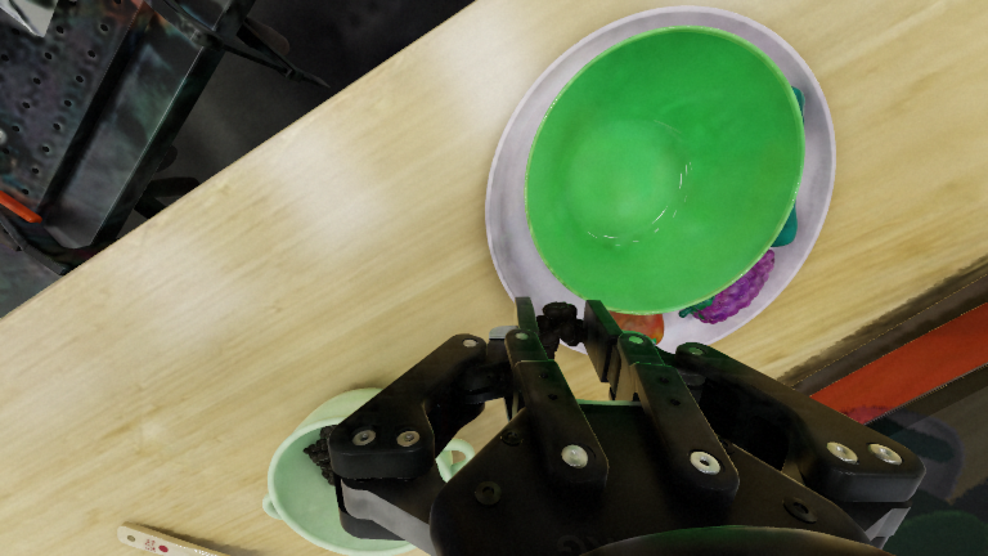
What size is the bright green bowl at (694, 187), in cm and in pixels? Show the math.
True size ≈ 15.8 cm
Edge pixels: (571, 77), (757, 262)
Apparent size = √((757 − 571)² + (262 − 77)²) = 262 px
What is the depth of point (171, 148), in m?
0.741
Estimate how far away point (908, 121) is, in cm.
25.6
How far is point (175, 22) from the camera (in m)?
0.260
